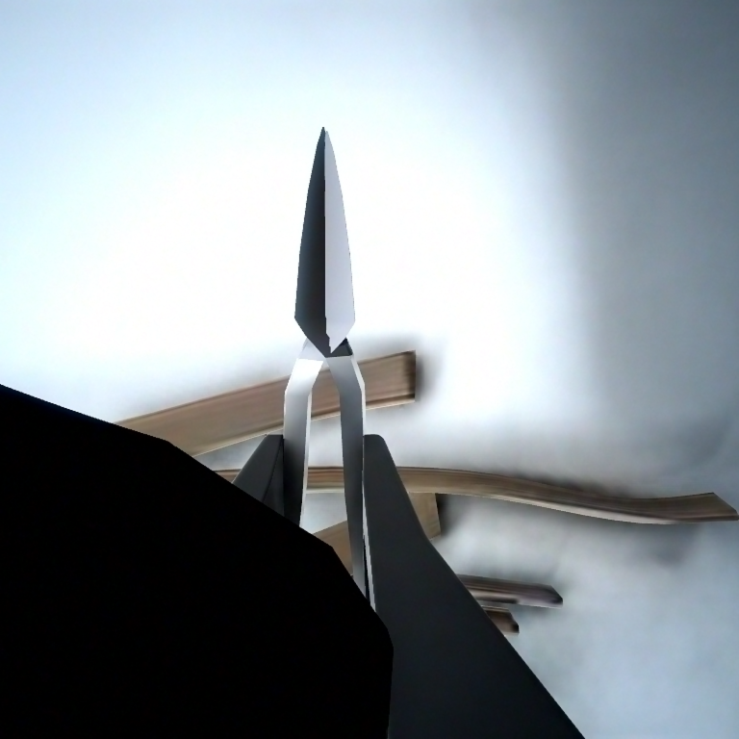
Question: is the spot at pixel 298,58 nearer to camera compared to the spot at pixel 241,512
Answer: no

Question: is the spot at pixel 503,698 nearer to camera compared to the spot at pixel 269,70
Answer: yes

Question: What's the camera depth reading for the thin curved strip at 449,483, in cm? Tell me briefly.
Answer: About 23.5 cm from the camera.

